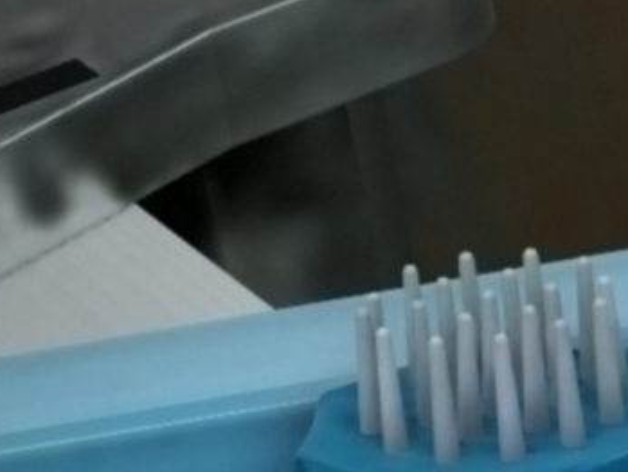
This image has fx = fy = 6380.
Verify: the surface at (24, 116) has smaller depth from the camera than the surface at (618, 96). Answer yes or no.

yes

What's the distance to the surface at (285, 145) from the camera position (inches)? Just the number.

40.0

What distance is there between the blue scrub brush at (535, 458) and the surface at (206, 164) (inches)? Just the number.

12.8

Estimate depth: the blue scrub brush at (535, 458). (Unit: inches) Just the number.

27.1

Give me the range from the camera to the surface at (443, 9). (Unit: inches) Just the number.

39.8

